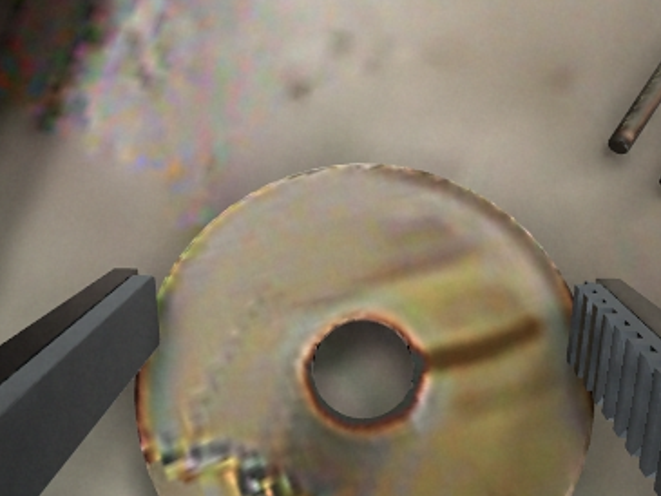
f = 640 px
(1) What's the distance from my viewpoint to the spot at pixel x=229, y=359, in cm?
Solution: 10.0 centimeters
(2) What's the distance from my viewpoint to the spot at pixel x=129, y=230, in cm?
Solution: 12.8 centimeters
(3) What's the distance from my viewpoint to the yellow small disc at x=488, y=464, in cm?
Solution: 9.2 centimeters
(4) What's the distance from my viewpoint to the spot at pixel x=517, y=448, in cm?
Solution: 9.3 centimeters
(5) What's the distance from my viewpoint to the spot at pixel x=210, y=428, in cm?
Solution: 9.6 centimeters
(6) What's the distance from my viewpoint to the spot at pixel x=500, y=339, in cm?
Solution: 9.8 centimeters
